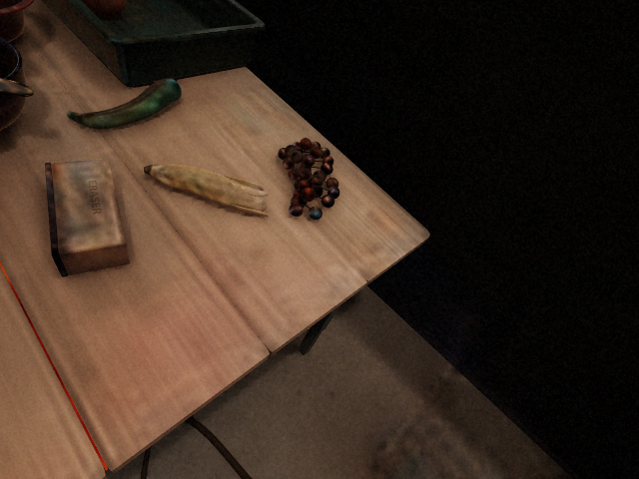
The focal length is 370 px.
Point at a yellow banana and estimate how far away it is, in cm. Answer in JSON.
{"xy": [176, 178], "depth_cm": 42.8}
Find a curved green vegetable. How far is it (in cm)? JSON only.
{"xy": [136, 109], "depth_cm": 48.4}
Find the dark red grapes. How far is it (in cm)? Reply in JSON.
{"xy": [293, 153], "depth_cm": 49.8}
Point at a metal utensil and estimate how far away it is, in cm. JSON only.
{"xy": [5, 84], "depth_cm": 37.1}
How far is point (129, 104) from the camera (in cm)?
48.1
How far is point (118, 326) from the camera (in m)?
0.330
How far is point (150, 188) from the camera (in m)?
0.437
